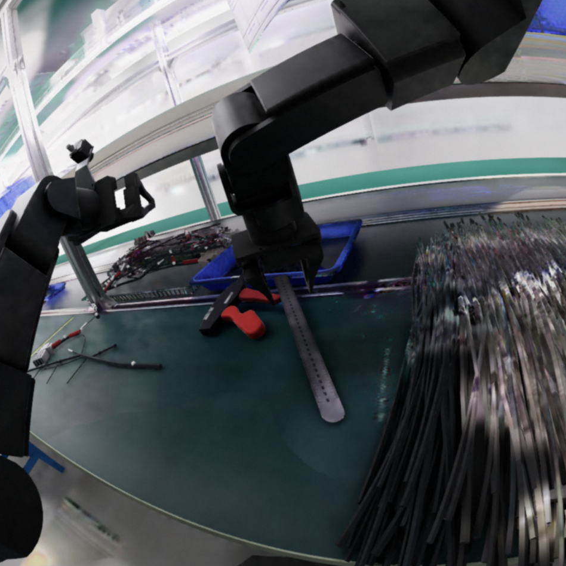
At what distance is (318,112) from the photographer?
23.0 centimetres

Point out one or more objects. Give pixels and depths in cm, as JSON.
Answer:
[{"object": "steel ruler", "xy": [307, 341], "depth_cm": 43.0}, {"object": "black wire harness", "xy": [41, 361], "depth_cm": 63.0}, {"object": "upright aluminium post", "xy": [43, 171], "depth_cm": 64.1}]

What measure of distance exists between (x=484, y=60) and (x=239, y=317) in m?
0.502

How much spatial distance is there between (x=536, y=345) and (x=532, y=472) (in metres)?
0.144

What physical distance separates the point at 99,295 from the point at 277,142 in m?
0.817

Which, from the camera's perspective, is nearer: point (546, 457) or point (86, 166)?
point (546, 457)

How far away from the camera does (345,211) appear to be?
3.354ft

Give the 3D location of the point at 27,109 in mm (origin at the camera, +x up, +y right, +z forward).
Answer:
(492, -722, 569)

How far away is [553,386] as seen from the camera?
0.607 ft

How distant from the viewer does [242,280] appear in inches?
23.89

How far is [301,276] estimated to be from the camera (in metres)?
0.584

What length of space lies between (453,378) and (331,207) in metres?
0.933

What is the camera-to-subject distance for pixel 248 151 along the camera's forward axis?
9.81 inches

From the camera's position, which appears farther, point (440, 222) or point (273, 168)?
point (440, 222)

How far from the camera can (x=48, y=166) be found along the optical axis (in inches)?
25.78

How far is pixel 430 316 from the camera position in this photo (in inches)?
14.48

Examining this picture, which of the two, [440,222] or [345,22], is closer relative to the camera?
[345,22]

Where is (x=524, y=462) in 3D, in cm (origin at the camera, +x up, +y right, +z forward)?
(-12.6, 17.0, 14.6)
